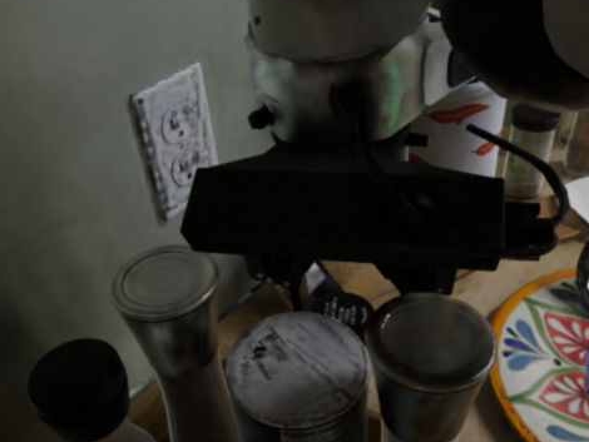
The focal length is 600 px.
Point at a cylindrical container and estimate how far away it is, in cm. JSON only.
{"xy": [283, 425], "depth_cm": 32.6}
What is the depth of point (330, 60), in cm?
26.3
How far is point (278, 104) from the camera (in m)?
0.29
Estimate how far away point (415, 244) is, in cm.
24.5
